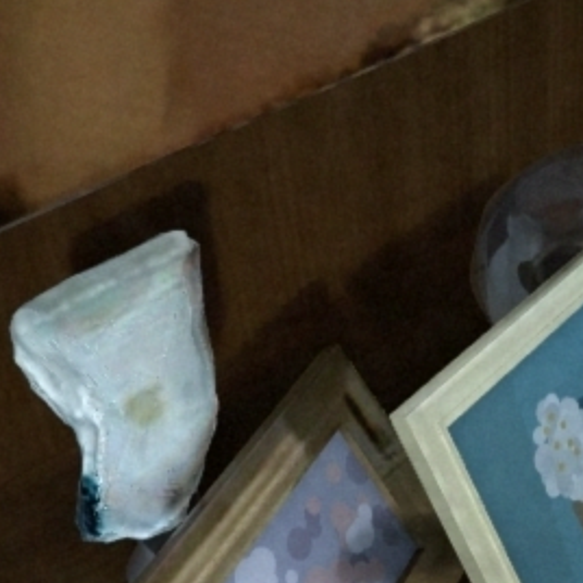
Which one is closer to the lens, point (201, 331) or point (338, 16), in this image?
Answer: Point (338, 16) is the nearer one.
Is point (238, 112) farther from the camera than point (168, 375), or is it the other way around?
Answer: Probably point (168, 375).
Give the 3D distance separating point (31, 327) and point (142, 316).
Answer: Just about 4.5 cm.
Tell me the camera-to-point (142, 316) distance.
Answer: I'd estimate 50.5 cm.
